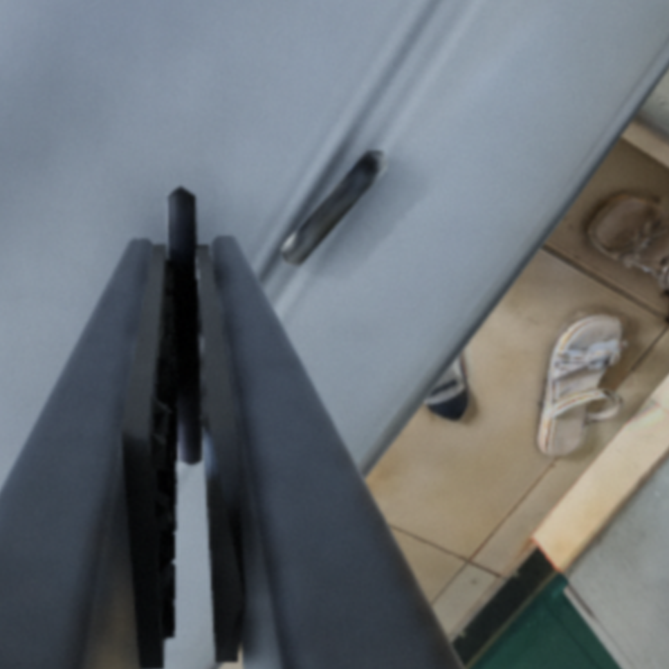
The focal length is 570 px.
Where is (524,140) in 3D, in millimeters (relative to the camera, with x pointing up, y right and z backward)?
(41, 36, -125)

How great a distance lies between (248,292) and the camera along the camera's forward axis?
0.064 meters

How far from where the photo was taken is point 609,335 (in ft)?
3.326

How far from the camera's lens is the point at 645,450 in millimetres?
1079

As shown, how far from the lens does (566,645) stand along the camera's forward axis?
3.841 ft

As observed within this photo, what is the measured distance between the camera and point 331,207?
0.117 meters

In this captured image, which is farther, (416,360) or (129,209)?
(416,360)

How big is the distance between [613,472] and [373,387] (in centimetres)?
106.6

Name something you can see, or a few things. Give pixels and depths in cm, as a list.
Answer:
- white sandal [571, 378]: 103.4 cm
- brown sandal [658, 250]: 96.9 cm
- dark offcut [342, 205]: 11.7 cm

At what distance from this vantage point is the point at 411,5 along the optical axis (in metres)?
0.108

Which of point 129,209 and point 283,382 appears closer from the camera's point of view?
point 283,382

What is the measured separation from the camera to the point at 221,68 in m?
0.103

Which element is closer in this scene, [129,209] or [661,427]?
[129,209]

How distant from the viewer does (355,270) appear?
0.128m

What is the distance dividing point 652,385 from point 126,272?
1154 millimetres

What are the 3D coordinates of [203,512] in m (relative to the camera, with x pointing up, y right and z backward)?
(-0.043, -0.035, -0.146)

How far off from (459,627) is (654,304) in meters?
0.690
